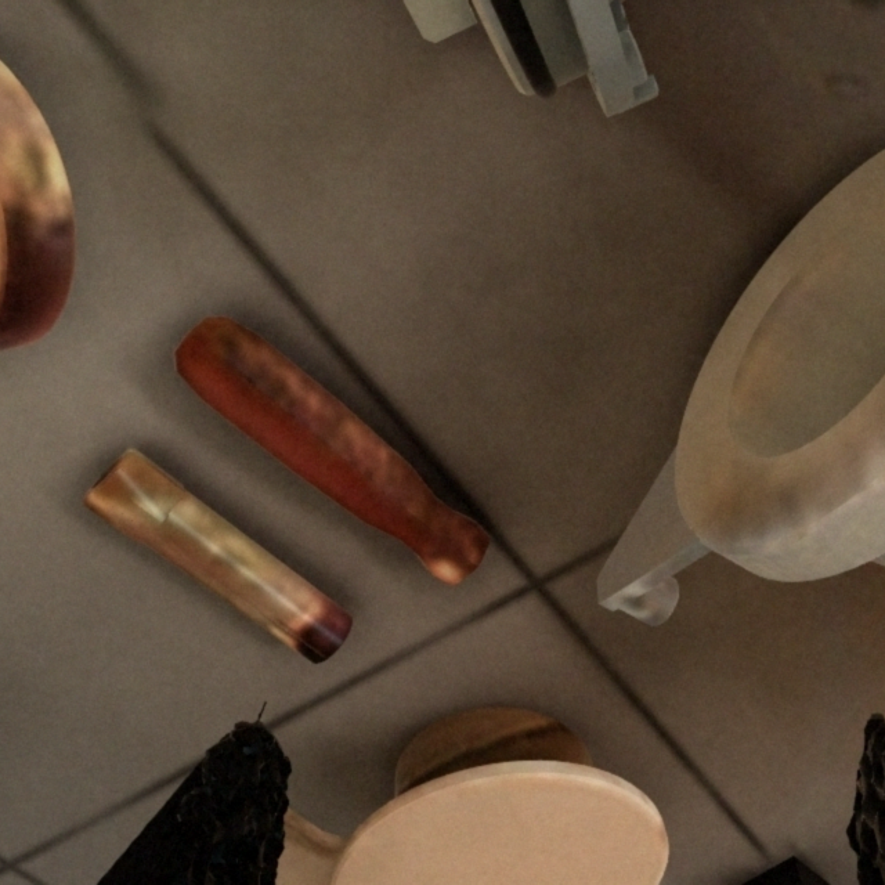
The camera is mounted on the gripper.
- Along the approach direction, how far is the dark red tool handle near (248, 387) past the fingertips (centimetres)?
- The dark red tool handle: 8.8 centimetres.
- Is the dark red tool handle on the left or right of the gripper as seen in the photo?
- Going by the photo, left.
- How should I move, left or right, to get my gripper in line with the long socket?
- It's left for the long socket.
